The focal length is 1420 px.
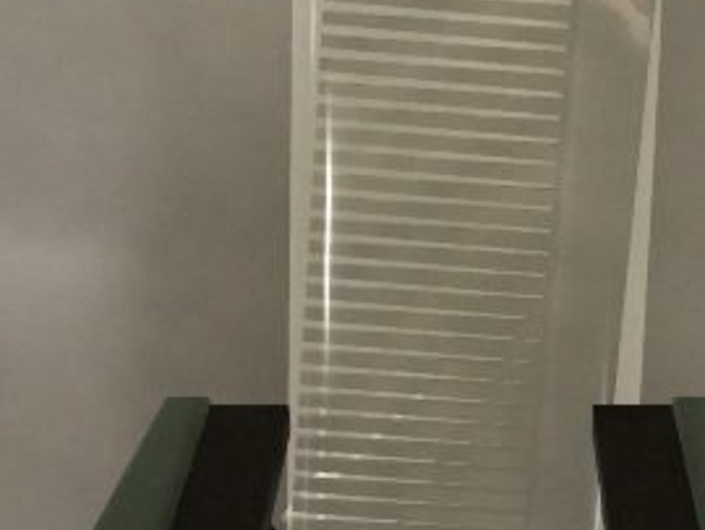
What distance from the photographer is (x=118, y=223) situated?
20.6 cm

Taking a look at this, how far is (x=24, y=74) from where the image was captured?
203mm

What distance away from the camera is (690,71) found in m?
0.195

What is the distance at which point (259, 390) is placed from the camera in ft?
0.687

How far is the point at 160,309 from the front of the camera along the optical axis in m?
0.208

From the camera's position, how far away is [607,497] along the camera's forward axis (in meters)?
0.120

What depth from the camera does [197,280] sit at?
0.679ft

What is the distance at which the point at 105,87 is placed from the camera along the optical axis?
202 millimetres

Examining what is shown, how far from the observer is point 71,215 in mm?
207
